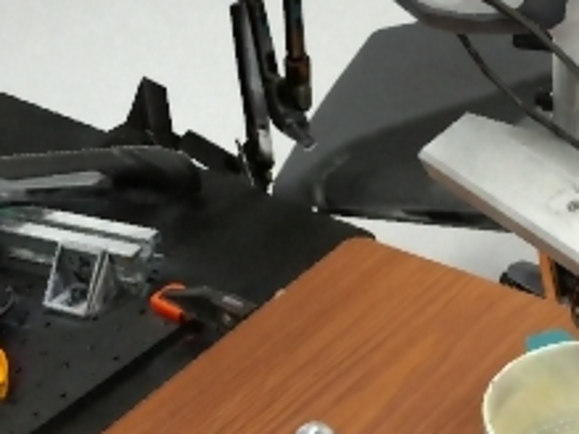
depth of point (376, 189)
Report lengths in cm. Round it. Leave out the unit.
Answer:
171
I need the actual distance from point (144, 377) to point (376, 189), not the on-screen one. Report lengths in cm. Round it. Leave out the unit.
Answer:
64
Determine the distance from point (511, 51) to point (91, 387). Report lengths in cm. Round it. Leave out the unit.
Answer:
101
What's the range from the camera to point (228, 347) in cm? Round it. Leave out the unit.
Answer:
107
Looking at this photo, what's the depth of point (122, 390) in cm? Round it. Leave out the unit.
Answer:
111
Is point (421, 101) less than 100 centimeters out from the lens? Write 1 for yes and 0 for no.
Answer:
0
